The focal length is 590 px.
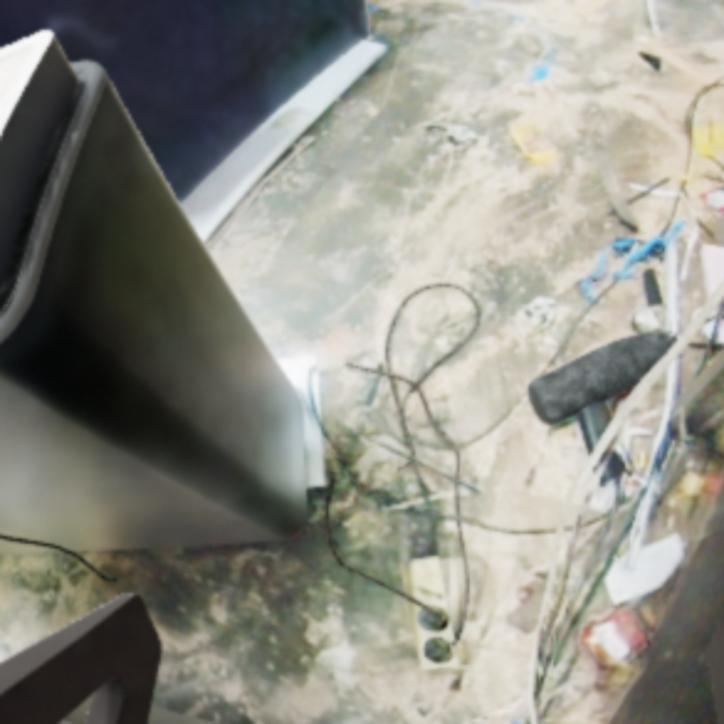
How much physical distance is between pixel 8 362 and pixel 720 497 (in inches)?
34.04

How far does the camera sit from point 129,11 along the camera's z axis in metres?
0.79

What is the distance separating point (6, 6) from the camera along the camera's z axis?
0.62 meters

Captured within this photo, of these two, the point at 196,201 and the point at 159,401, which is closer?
the point at 159,401

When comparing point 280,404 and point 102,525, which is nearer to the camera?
point 102,525

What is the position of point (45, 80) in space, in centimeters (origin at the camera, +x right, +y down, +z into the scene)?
(-21.5, -18.6, 32.4)

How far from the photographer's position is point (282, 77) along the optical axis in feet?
3.84

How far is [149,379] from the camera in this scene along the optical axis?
425mm

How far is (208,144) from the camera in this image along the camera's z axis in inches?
43.84

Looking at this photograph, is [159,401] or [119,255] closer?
[119,255]

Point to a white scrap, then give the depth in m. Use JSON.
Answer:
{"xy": [656, 567], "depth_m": 0.727}

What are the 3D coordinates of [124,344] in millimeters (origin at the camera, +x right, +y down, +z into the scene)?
(-167, -14, 393)

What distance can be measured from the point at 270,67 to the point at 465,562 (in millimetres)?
1018

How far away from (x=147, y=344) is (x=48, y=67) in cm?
21.5

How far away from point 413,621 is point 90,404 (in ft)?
1.82

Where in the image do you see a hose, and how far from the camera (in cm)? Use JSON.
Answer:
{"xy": [646, 381], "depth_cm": 53.8}

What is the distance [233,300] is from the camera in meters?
0.65

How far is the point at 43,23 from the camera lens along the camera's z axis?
68.2 centimetres

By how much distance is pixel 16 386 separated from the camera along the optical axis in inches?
12.55
